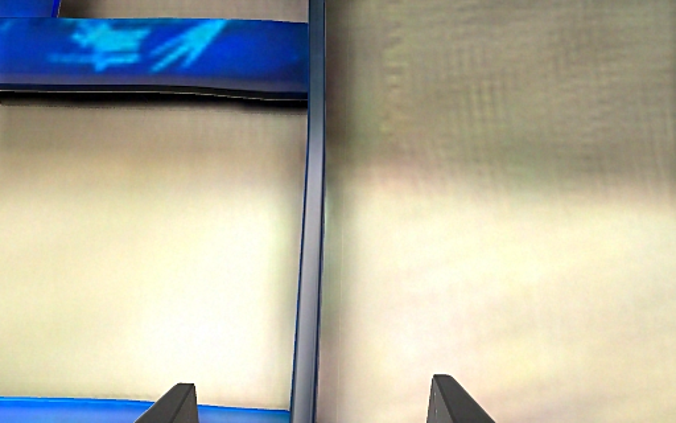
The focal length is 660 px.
Input: Is pixel (415, 276) less than 12cm from the camera? (yes/no)
Output: no
Input: Depth estimate for pixel (565, 323), please. (Unit: cm)
Output: 17.6
Input: Does pixel (559, 165) sit beyond the 10cm mark from the camera? (yes/no)
Output: yes
Input: Depth reading at pixel (528, 196)? (Unit: cm)
Output: 18.7
